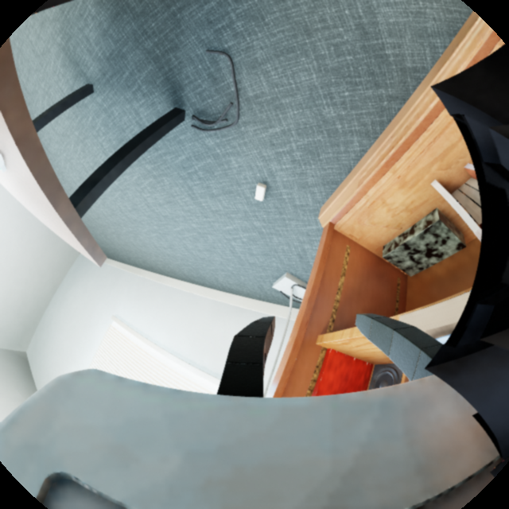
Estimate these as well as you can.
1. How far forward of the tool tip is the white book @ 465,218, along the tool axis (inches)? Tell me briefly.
Around 5.6 inches forward.
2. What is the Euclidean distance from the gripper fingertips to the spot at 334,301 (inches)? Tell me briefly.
Approximately 17.5 inches.
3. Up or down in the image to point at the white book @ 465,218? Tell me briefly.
Up, as the camera sees it.
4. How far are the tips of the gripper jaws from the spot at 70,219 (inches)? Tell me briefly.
approx 15.4 inches
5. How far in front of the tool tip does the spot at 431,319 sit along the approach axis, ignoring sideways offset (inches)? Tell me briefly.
1.6 inches.
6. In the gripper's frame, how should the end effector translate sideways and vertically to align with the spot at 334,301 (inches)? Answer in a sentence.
You'd move 5.4 inches right and 4.1 inches down.
